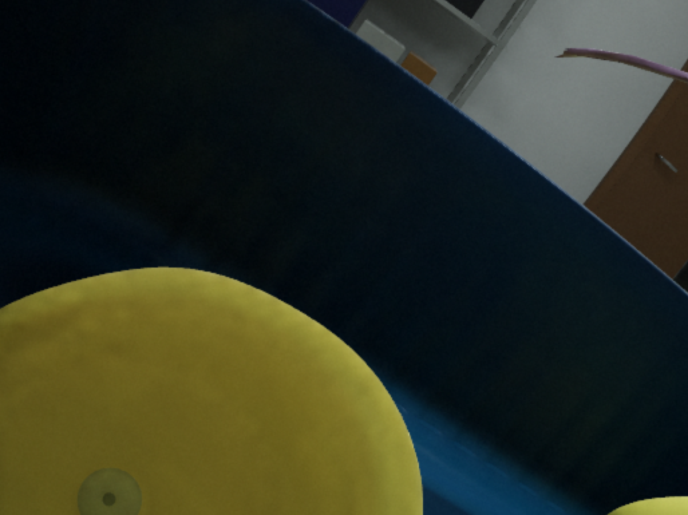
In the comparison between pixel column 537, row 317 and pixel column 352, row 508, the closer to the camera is pixel column 352, row 508.
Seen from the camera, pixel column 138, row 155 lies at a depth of 14.3 centimetres.
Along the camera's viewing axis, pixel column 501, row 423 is 16.8 centimetres out.
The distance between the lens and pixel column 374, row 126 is 14.7 centimetres.
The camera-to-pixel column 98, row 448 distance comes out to 5.5 centimetres.
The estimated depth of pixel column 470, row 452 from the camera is 16.7 centimetres.
